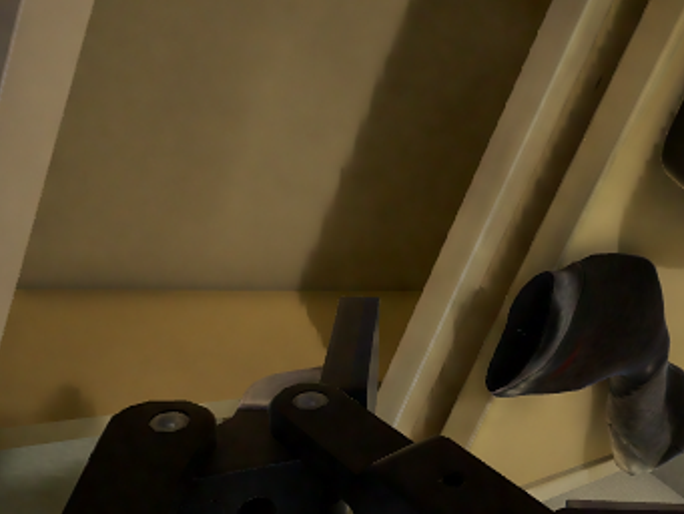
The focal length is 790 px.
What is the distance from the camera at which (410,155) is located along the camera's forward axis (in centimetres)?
56.3

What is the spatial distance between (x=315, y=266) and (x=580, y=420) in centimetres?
20.9

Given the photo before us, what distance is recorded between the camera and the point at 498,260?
1.311 ft

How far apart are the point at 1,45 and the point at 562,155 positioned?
0.840 feet

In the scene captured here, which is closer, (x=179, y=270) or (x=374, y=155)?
(x=179, y=270)

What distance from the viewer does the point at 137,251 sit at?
18.24 inches

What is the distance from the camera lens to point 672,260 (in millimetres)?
450

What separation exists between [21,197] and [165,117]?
0.597 ft

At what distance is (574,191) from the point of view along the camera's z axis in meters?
0.359

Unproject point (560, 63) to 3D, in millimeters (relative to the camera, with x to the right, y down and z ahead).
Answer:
(99, -88, 347)

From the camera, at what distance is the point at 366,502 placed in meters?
0.094

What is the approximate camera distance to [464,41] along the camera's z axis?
53.9cm

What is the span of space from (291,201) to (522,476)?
0.739 ft

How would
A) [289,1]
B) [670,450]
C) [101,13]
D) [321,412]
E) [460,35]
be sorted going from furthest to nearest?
1. [460,35]
2. [670,450]
3. [289,1]
4. [101,13]
5. [321,412]

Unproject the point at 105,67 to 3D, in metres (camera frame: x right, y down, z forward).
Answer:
(-0.112, -0.091, 0.399)

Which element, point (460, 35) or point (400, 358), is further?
point (460, 35)

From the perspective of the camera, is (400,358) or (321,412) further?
(400,358)

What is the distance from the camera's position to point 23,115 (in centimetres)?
24.6

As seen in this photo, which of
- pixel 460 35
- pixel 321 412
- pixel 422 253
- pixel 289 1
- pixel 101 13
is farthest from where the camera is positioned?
pixel 422 253

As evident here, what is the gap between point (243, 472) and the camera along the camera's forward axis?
10.8cm

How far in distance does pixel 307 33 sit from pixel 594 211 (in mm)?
200

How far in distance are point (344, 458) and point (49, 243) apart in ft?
1.189

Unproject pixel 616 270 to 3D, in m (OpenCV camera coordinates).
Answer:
(0.136, 0.006, 0.375)
